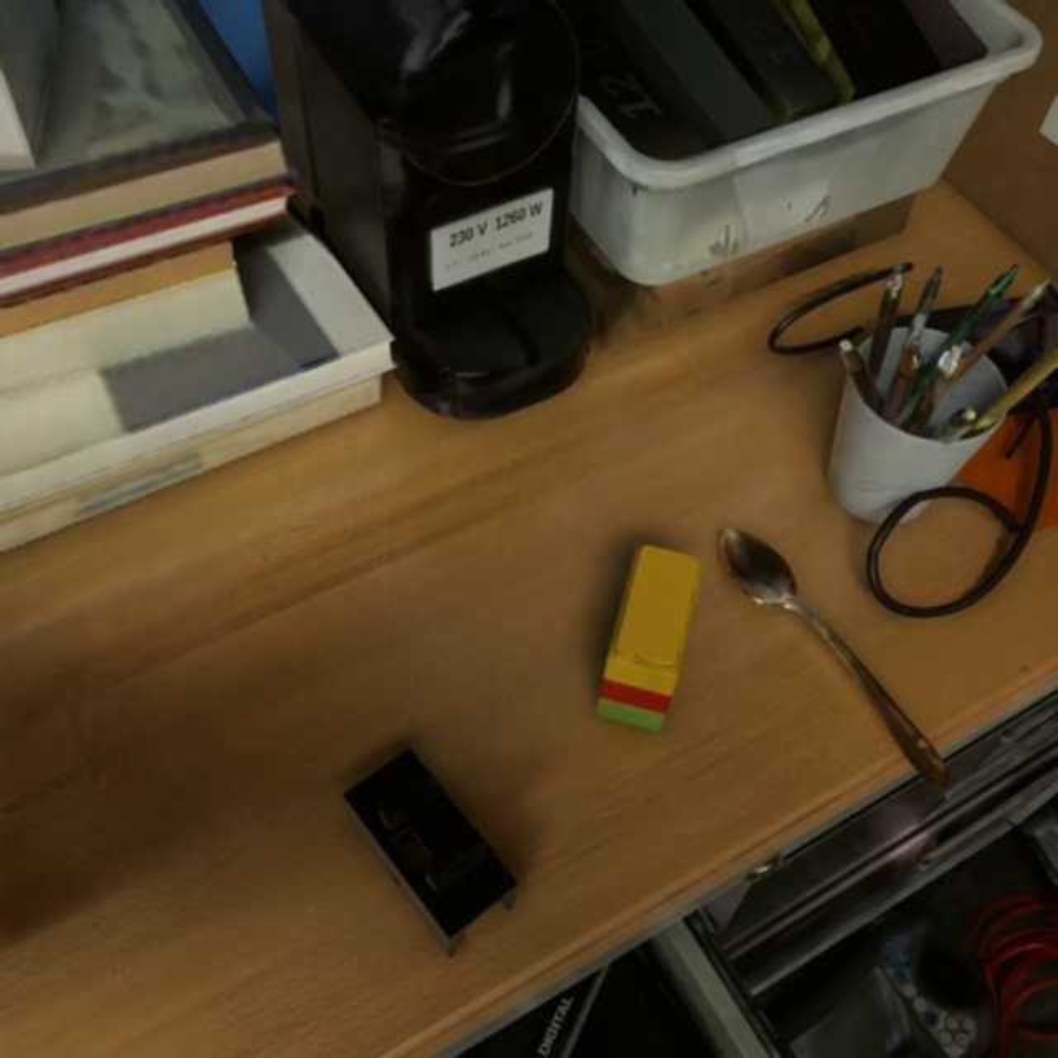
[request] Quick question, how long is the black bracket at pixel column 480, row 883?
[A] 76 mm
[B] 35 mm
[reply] [A] 76 mm
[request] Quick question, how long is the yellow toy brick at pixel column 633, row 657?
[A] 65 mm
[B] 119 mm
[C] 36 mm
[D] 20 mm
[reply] [A] 65 mm
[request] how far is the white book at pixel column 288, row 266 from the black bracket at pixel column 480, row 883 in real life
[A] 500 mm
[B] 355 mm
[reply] [B] 355 mm
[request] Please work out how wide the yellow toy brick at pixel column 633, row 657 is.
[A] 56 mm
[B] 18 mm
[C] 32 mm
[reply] [C] 32 mm
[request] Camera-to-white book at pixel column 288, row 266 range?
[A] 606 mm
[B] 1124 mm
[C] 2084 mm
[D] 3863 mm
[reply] [A] 606 mm
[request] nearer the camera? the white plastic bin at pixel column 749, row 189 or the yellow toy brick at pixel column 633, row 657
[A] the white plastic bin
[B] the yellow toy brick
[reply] [B] the yellow toy brick
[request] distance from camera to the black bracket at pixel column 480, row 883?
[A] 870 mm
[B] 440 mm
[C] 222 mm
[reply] [B] 440 mm
